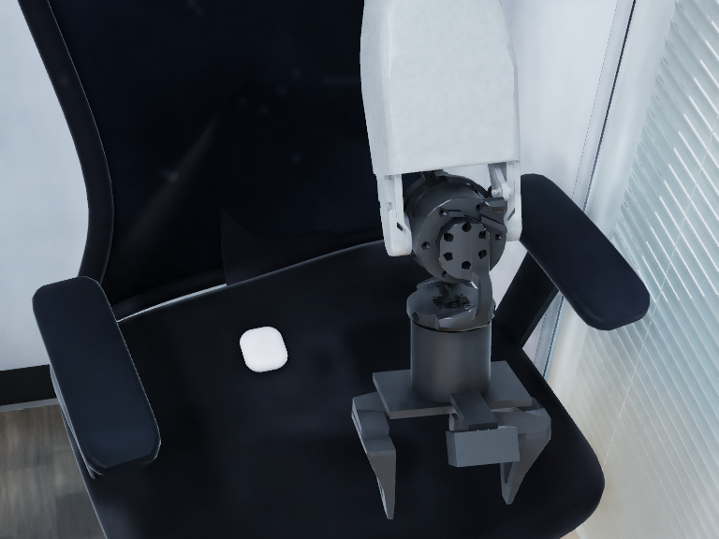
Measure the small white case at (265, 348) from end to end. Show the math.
True size ≈ 5.1 cm
Edge pixels: (243, 355), (284, 343)
Size in the image = sqrt((284 - 243)^2 + (355 - 343)^2) = 43 px
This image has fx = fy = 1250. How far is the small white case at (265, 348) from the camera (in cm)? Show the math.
Depth = focal length * true size / size in the image = 1250 * 5.1 / 43 = 148.3 cm
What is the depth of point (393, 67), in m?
0.80
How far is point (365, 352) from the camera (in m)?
1.54
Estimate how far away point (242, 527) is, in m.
1.36
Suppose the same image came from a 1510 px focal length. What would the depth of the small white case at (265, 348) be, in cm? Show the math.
Depth = focal length * true size / size in the image = 1510 * 5.1 / 43 = 179.1 cm
